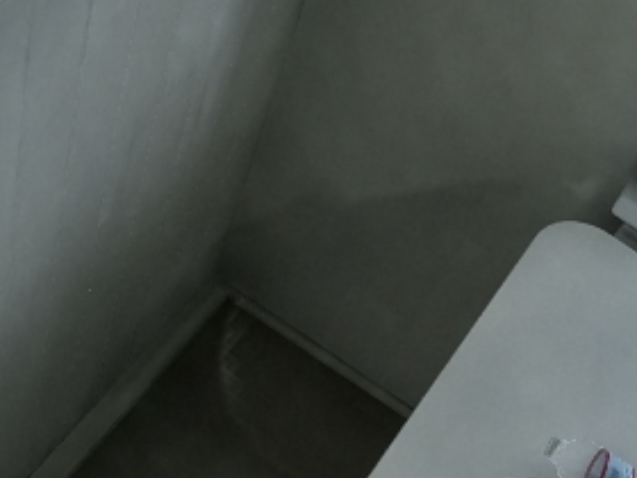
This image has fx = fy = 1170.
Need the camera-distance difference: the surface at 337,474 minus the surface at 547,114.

0.47 m

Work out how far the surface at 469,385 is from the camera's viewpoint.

1.32 m

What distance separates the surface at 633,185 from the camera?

1.54 m

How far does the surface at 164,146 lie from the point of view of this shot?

1.51 m

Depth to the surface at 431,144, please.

1.72 m

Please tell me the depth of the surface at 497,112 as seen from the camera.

1.61 m

